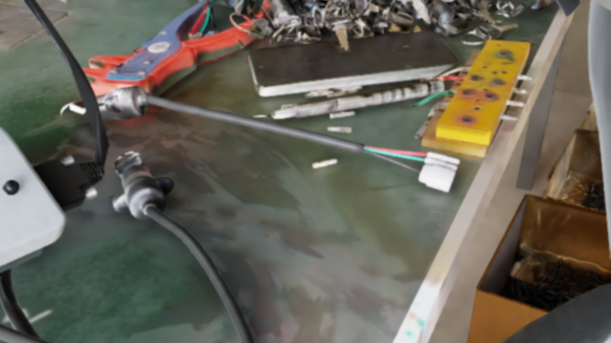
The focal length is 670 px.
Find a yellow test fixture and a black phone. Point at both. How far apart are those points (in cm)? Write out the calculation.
Yellow test fixture: pixel (490, 70), depth ≈ 52.2 cm
Black phone: pixel (396, 61), depth ≈ 57.0 cm
Offset across the image ≈ 6.7 cm
Depth offset = 57.0 − 52.2 = 4.8 cm
Distance = √(offset across the image² + depth offset²) = √(6.7² + 4.8²) = 8.2 cm
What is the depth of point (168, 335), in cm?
36.4
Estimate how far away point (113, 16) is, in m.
0.736
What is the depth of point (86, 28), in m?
0.714
